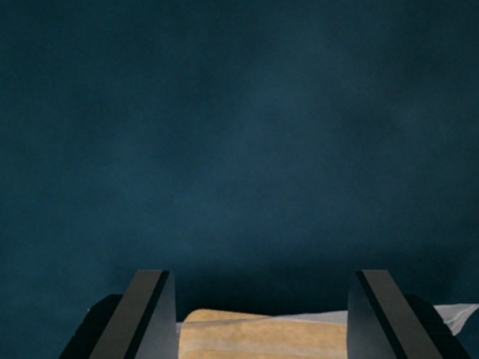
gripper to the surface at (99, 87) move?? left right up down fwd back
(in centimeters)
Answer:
left by 4.6 / up by 4.2 / forward by 5.9
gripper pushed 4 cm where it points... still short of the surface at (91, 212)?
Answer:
Yes.
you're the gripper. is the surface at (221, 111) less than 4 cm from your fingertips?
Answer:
No.
